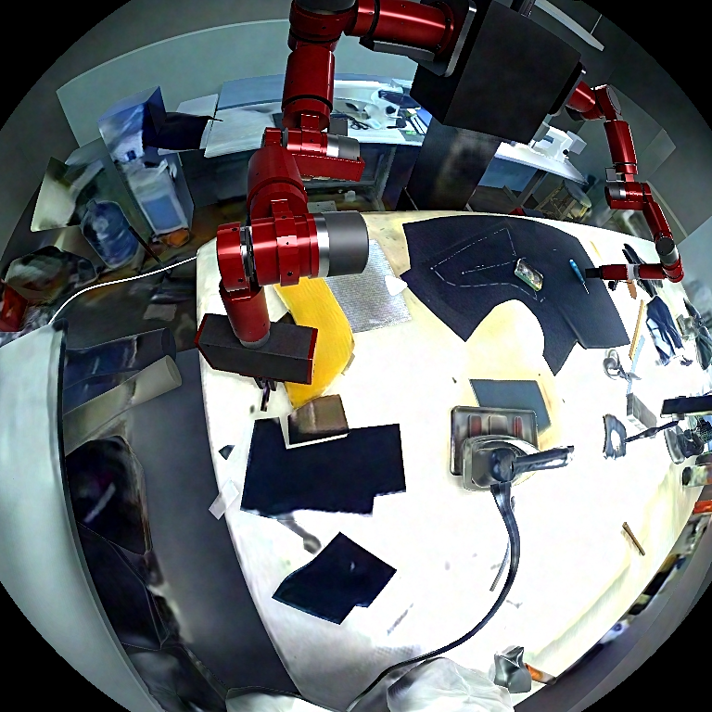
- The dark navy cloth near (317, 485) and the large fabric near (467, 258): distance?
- 59.5 cm
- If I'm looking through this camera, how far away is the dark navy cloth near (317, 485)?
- 42.4 cm
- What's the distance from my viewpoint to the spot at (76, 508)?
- 48.7 cm
